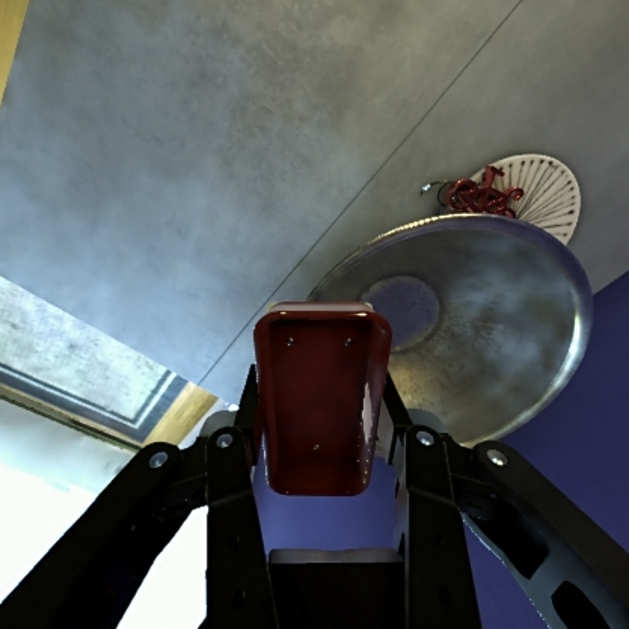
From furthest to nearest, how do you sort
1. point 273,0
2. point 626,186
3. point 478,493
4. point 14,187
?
1. point 626,186
2. point 14,187
3. point 273,0
4. point 478,493

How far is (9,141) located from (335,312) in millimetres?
264

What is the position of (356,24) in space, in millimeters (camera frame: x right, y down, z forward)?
(25, -175, 154)

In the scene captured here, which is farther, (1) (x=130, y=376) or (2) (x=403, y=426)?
(1) (x=130, y=376)

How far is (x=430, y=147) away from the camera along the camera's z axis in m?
0.187

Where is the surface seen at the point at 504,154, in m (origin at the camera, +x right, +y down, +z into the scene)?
(0.135, -0.116, 0.191)

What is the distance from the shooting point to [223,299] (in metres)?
0.235

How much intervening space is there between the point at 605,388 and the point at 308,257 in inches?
10.55

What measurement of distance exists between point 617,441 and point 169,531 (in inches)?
11.76

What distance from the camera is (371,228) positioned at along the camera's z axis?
212mm

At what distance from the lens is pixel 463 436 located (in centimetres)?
22.8

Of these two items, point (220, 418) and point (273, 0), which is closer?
point (220, 418)

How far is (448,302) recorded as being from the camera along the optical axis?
24.1cm

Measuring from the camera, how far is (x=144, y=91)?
16.3 cm

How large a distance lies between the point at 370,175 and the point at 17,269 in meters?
0.302

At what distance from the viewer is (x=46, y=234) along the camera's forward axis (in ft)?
0.661

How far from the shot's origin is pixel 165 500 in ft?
0.250
